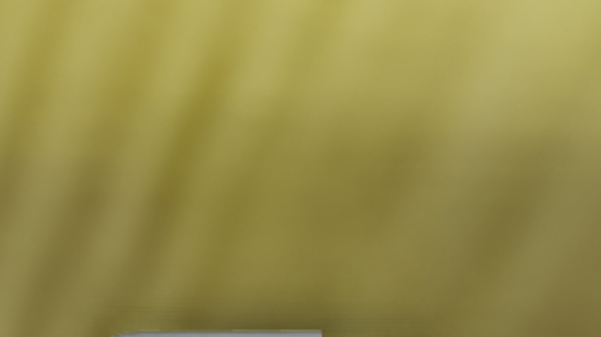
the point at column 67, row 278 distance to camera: 113 mm
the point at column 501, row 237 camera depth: 111 mm
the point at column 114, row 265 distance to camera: 113 mm
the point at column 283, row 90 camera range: 104 mm
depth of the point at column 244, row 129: 106 mm
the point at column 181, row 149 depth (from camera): 107 mm
